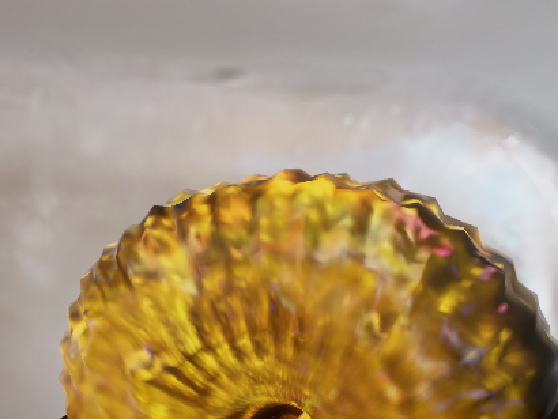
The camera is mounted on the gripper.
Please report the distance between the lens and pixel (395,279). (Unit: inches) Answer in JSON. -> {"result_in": 2.8}
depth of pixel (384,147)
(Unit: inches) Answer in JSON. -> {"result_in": 6.1}
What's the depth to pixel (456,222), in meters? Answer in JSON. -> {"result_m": 0.081}
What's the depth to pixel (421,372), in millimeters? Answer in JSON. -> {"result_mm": 71}
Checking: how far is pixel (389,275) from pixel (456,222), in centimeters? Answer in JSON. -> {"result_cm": 1.7}
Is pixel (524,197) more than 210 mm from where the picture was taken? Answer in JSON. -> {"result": false}
